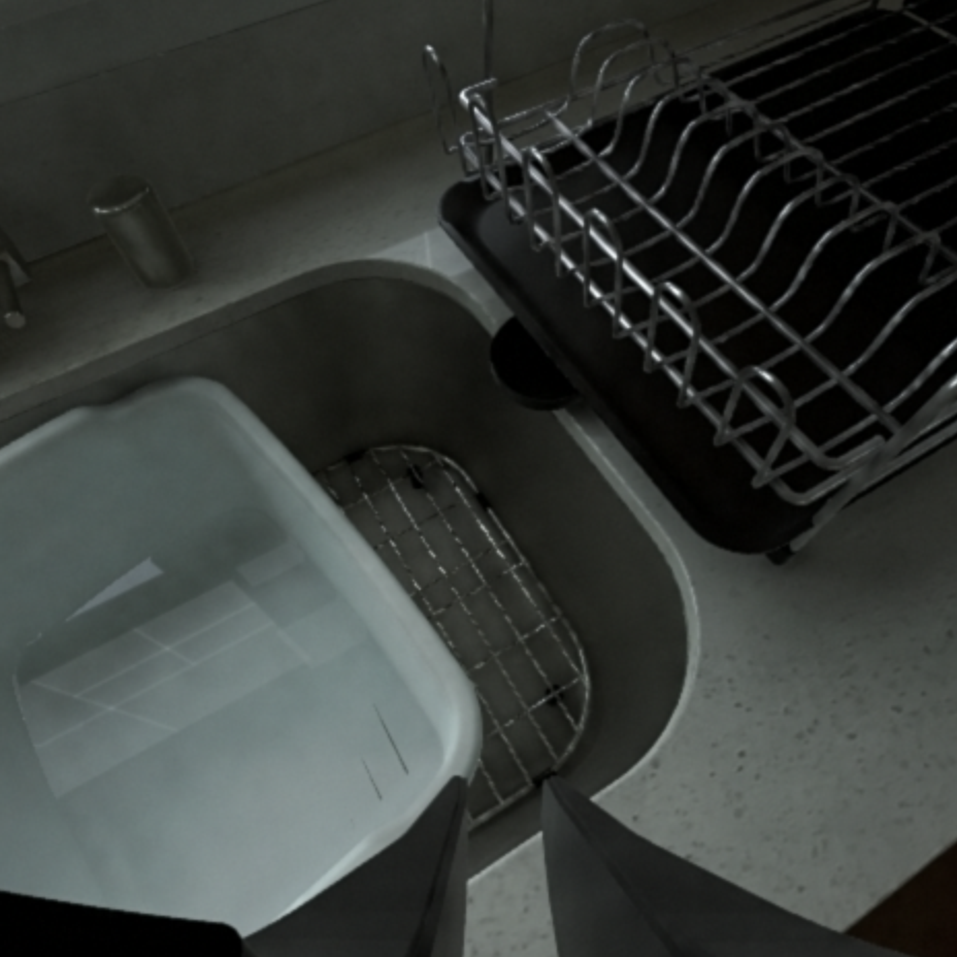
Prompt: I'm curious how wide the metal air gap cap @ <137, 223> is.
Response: 0.041 m.

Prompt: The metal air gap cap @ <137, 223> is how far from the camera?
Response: 0.429 m.

